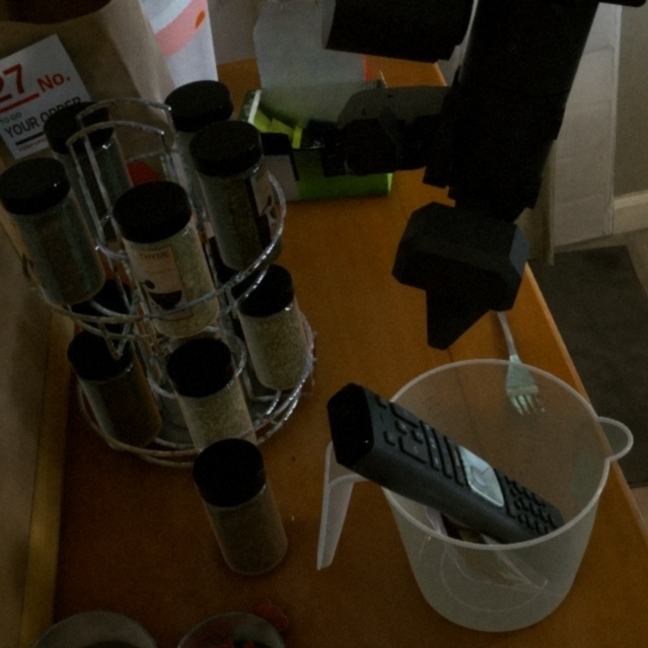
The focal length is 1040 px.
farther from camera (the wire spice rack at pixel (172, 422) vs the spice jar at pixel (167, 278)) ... wire spice rack
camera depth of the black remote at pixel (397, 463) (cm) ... 55
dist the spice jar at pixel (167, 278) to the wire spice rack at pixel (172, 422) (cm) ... 20
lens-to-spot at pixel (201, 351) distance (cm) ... 70
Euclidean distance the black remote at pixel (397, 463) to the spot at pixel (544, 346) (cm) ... 28
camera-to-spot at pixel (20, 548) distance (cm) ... 66
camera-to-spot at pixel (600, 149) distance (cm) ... 206
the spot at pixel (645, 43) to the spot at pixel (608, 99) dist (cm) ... 12
